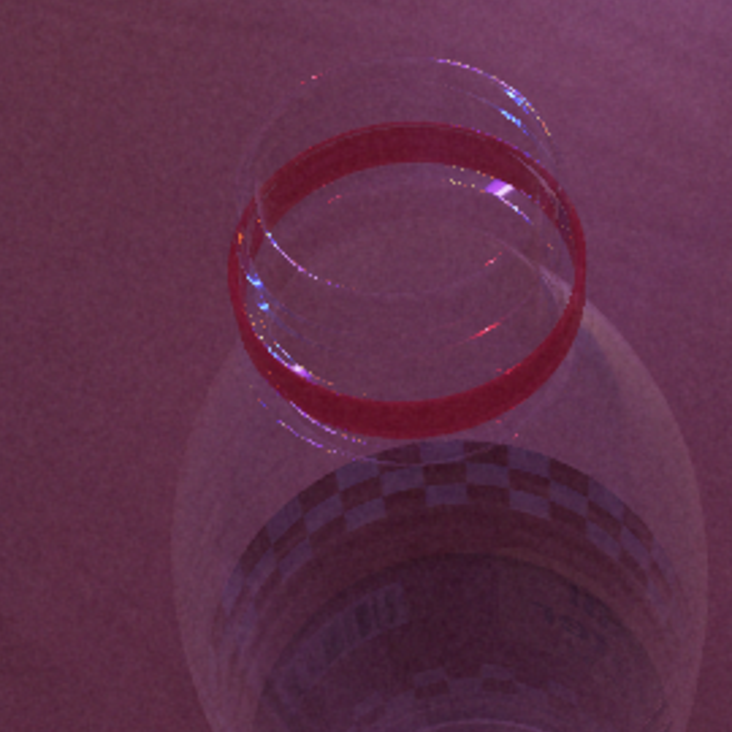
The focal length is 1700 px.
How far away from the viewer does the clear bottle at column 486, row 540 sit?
15.6 centimetres
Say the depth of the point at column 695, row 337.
39.5 centimetres
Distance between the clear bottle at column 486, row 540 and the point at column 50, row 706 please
22.4 centimetres
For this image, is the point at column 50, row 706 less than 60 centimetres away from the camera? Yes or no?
yes
